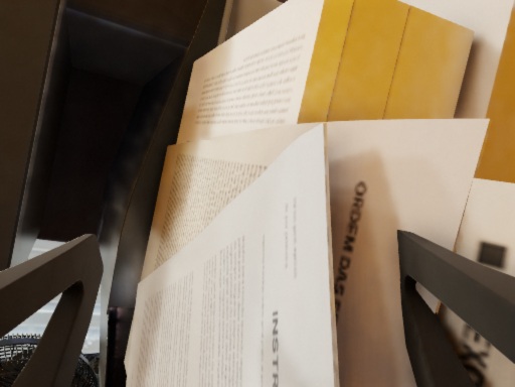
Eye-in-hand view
How far would the fingers have to move in a straight line to touch pixel (4,166)?
[a] 0.24 metres
[b] 0.14 metres

[a] 0.24 metres

Tell me the distance from the viewpoint to pixel (13,118).
[a] 0.14 metres
[b] 0.59 metres
[c] 0.29 metres

[c] 0.29 metres

Which side would I find pixel (13,118) on relative to my fingers, left or right?
[a] right
[b] left

[b] left

Tell the distance of the fingers tips to pixel (248,173).
[a] 0.03 metres
[b] 0.01 metres
[c] 0.07 metres
[d] 0.02 metres

[c] 0.07 metres

